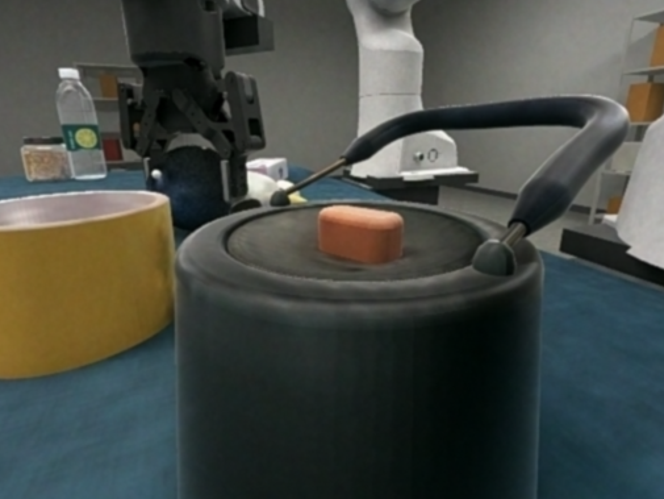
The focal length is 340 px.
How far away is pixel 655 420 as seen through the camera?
0.115 m

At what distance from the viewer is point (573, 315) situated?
0.581 ft

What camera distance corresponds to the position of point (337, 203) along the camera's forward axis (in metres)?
0.111

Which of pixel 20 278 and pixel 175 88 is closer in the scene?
pixel 20 278

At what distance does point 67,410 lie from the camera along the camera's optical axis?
4.77 inches

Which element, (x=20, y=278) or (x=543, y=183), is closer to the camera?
(x=543, y=183)

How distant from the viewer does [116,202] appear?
0.198 metres

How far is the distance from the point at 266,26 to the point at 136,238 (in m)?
0.261

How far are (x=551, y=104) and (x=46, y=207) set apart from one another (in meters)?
0.237

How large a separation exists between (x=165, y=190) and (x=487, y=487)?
0.296m

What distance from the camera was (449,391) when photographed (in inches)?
1.95

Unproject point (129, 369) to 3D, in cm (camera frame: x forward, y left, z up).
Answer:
(14.1, 8.1, -4.7)

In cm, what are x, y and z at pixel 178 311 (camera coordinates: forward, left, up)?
(6.4, 2.8, -1.1)

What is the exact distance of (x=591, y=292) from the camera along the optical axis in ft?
0.657

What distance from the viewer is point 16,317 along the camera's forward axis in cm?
13.0

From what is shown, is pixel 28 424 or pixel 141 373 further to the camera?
pixel 141 373

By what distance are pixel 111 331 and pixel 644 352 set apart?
0.224 metres
